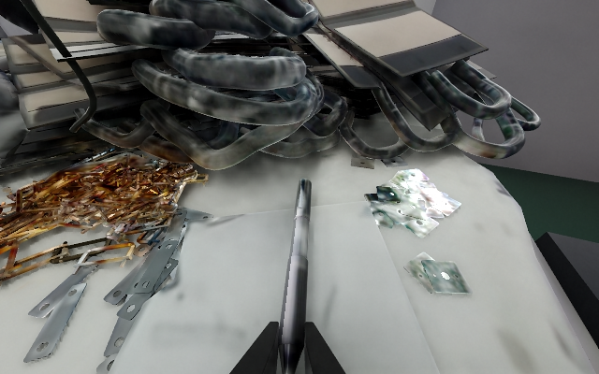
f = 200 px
Of the pen @ (289, 332) and the surface at (487, 84), the more distant from the viewpoint is the surface at (487, 84).
The direct distance between the loose metal strip @ (51, 325) and the surface at (108, 334) works out to 3 centimeters.
The pen @ (289, 332) and the surface at (241, 25) are 19 centimeters apart.
The 3D distance between the surface at (422, 67) and the surface at (487, 84) comes to 10 centimeters.
distance from the surface at (393, 7) to the surface at (154, 294) is roughly 49 centimeters
Checking the loose metal strip @ (51, 325) against the surface at (98, 279), the farther from the camera turns out to be the surface at (98, 279).
